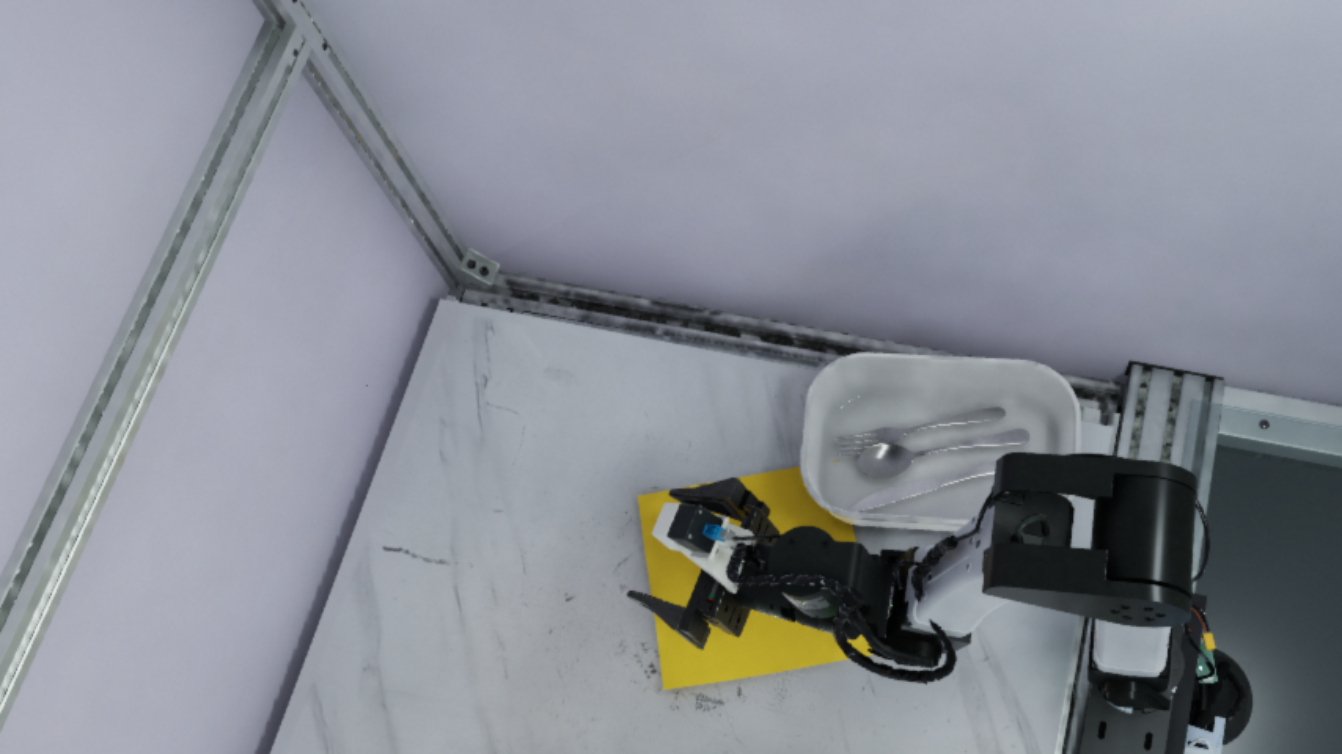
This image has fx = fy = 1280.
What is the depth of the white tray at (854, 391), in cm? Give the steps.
True span ~ 25.9 cm
Edges: (801, 436), (1081, 449)
Span in the image = sqrt((1081 - 801)**2 + (449 - 436)**2) = 280 px
Depth = focal length * true span / span in the image = 1280 * 25.9 / 280 = 118.4 cm
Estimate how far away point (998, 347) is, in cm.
131.7
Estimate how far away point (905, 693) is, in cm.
117.4
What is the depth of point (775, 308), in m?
1.36
